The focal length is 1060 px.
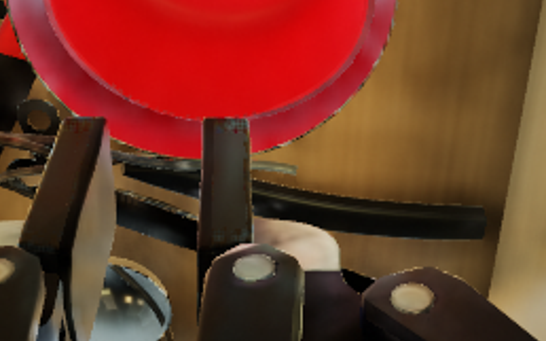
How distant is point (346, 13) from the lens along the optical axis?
243mm

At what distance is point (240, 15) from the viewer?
0.269m

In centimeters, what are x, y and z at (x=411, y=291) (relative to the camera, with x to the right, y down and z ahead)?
(1.6, 1.4, 12.3)

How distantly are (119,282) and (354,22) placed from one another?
13.4cm

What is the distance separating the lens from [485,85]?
291 millimetres

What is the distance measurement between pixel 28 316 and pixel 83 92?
0.441 ft

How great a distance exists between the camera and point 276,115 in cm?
25.5

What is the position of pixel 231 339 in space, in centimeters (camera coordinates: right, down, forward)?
(-0.4, 1.8, 11.6)

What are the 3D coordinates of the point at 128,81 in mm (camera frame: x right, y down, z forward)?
(-35, -21, 253)

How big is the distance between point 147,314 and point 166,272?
1.4cm

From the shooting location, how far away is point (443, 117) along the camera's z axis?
11.70 inches

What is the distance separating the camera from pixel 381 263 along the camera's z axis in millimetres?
329

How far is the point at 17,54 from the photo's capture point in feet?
0.905

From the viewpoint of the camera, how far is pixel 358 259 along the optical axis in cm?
32.8

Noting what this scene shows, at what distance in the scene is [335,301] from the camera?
130 mm
